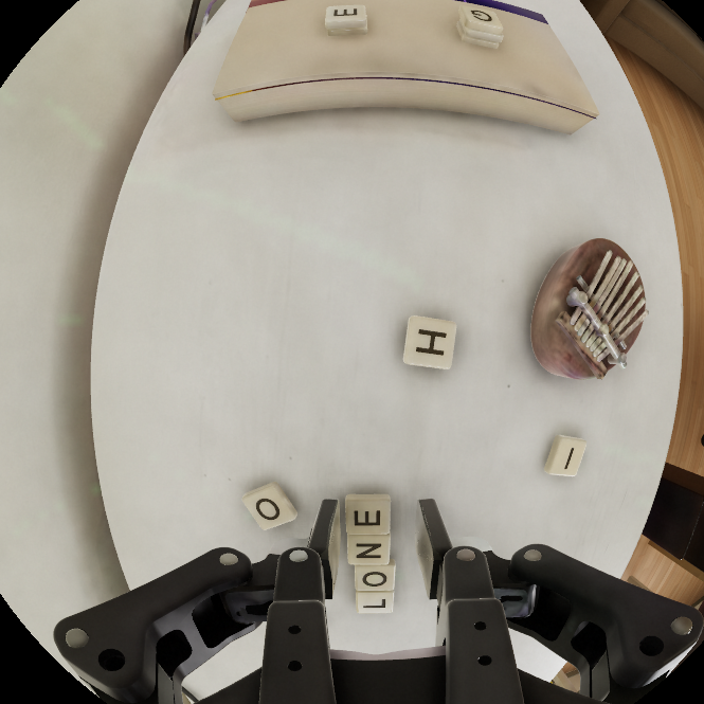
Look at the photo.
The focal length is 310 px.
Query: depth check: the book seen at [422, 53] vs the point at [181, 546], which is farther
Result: the point at [181, 546]
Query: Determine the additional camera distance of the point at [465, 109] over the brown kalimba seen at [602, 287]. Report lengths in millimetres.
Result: about 21 millimeters
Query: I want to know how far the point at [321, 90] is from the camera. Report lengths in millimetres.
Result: about 104 millimeters
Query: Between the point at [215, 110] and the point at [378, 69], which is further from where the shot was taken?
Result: the point at [215, 110]
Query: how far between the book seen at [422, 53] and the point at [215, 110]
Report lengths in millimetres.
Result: about 114 millimeters
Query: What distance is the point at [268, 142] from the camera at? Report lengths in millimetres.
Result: about 124 millimeters
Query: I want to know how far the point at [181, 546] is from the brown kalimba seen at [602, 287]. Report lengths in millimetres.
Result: about 242 millimeters
